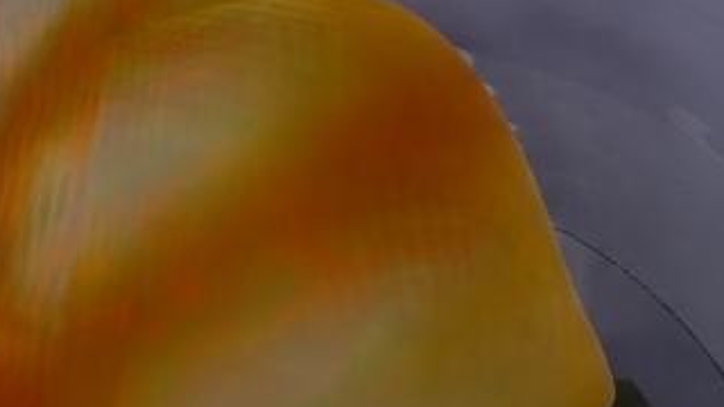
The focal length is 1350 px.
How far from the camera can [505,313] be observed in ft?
0.402

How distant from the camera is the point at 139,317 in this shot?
0.120 m

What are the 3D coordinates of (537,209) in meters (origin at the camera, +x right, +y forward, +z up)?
(0.016, 0.126, 0.000)

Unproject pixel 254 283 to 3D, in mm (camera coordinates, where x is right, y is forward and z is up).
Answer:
(-9, 118, -7)

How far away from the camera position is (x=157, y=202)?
0.397 ft

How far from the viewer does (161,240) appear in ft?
0.395

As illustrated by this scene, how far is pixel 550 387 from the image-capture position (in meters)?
0.128

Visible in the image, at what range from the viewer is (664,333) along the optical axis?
186 mm

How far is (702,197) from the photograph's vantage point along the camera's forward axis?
0.594ft

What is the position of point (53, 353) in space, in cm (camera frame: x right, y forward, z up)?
(-2.8, 12.4, -1.4)

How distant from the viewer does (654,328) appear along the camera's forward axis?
0.612 ft

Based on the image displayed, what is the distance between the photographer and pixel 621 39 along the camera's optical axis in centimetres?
18.3

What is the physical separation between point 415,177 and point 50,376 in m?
0.038
